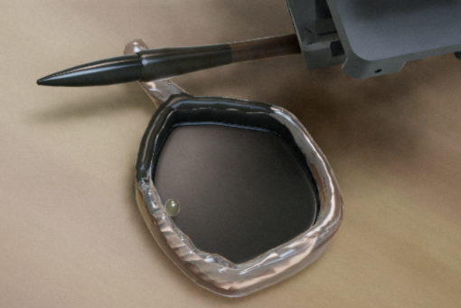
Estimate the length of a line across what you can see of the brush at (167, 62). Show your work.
True size ≈ 1.1 cm
Edge pixels: (165, 47), (170, 77)
Size in the image = √((170 − 165)² + (77 − 47)²) = 30 px
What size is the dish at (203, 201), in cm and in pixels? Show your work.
True size ≈ 7.1 cm
Edge pixels: (135, 185), (341, 192)
Size in the image = √((341 − 135)² + (192 − 185)²) = 206 px
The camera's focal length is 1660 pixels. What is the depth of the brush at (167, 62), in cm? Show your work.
Depth = focal length × true size ÷ size in the image = 1660 × 1.1 ÷ 30 = 60.9 cm
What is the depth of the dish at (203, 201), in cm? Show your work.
Depth = focal length × true size ÷ size in the image = 1660 × 7.1 ÷ 206 = 57.2 cm
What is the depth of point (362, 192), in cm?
60.5
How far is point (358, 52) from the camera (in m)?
0.514
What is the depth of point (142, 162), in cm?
57.4
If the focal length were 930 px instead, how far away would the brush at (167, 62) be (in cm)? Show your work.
Depth = focal length × true size ÷ size in the image = 930 × 1.1 ÷ 30 = 34.1 cm
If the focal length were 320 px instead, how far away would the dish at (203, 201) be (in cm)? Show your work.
Depth = focal length × true size ÷ size in the image = 320 × 7.1 ÷ 206 = 11.0 cm
